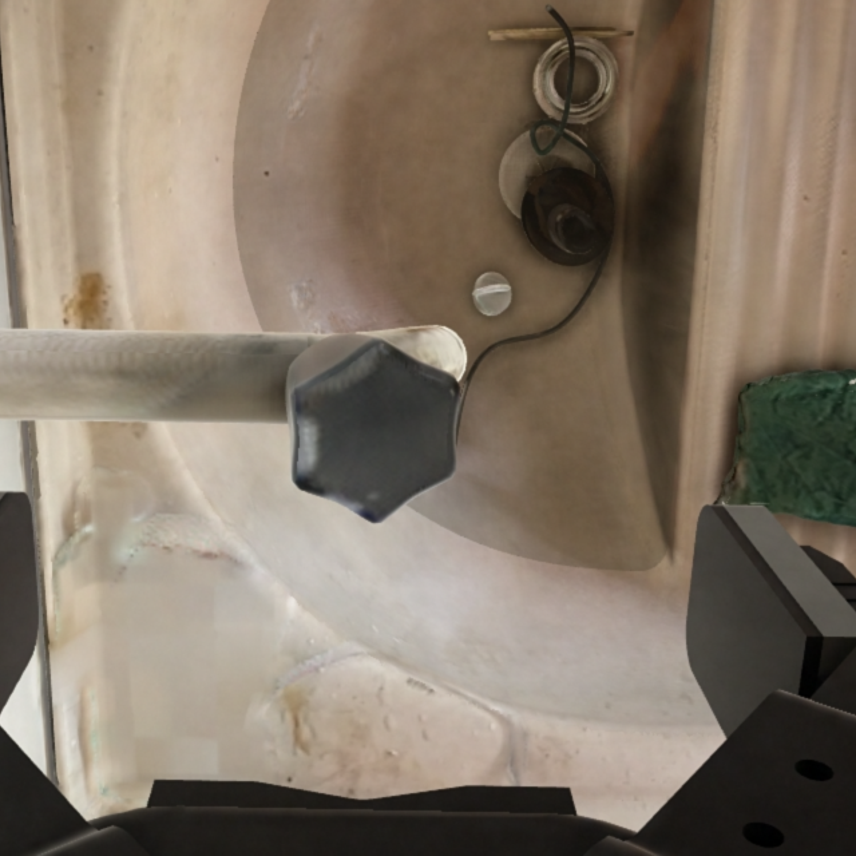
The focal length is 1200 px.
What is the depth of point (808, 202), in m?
0.582
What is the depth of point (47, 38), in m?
0.470
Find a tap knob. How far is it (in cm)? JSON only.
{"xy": [373, 401], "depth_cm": 19.7}
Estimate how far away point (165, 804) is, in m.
0.087
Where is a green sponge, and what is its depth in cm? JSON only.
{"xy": [841, 419], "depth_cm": 58.4}
